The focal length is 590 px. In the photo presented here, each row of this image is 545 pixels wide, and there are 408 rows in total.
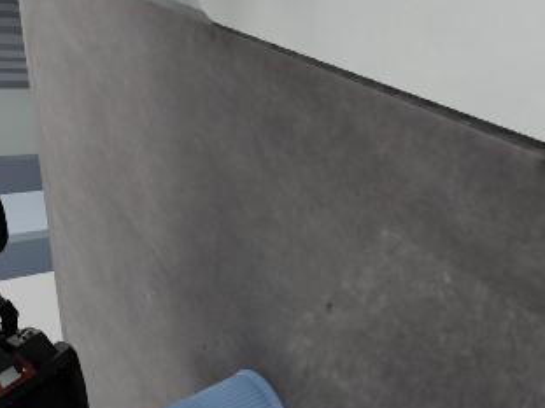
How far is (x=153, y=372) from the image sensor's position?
1.961 feet

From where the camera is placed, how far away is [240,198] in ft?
1.329

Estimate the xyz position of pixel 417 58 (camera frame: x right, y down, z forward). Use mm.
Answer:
(65, -61, 266)

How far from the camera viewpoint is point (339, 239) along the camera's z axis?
12.79 inches

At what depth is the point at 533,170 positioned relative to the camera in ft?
0.722

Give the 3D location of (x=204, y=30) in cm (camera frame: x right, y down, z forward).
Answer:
(-3.7, -10.3, 41.1)

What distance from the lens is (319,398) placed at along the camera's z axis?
0.362 metres

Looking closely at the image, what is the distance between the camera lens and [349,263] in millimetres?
320

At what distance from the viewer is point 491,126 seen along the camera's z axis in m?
0.247

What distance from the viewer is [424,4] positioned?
0.853 ft

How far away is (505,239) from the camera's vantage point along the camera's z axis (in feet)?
0.765
